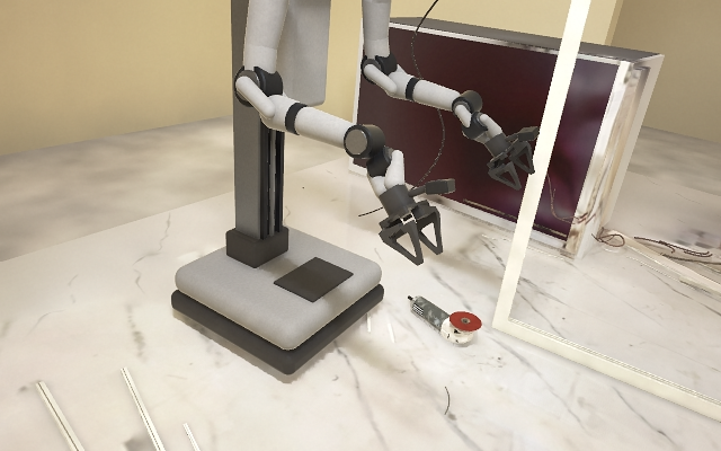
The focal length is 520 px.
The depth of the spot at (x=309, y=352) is 1.4 m.
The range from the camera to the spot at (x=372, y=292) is 1.7 m.
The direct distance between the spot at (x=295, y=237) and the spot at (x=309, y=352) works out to 0.5 m.
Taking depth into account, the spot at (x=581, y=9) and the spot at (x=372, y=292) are 1.0 m apart.
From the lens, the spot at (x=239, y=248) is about 1.6 m away.
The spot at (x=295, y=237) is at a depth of 1.8 m.
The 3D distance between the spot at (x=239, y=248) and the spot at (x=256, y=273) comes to 0.1 m.
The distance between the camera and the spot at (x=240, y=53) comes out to 1.4 m.
